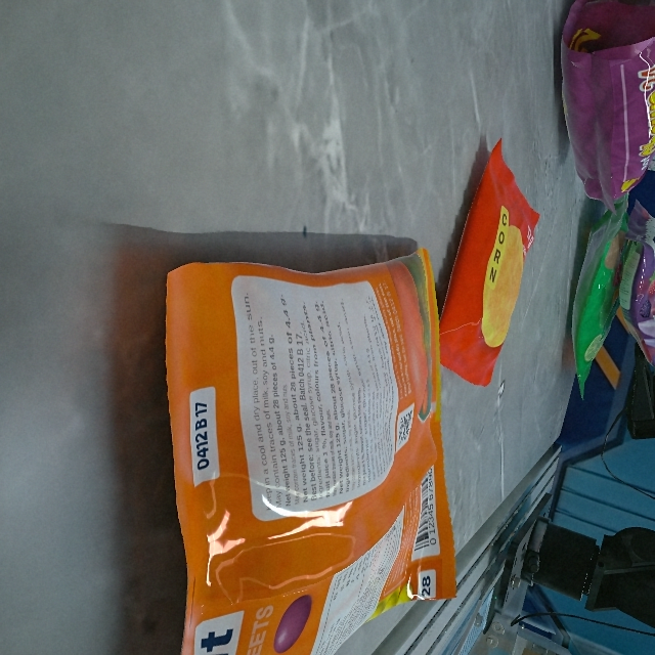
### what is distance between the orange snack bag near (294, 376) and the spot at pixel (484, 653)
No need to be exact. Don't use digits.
seventy centimetres

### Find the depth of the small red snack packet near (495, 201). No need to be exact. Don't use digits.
twenty-nine centimetres

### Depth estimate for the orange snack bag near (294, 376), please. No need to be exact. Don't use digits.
fourteen centimetres

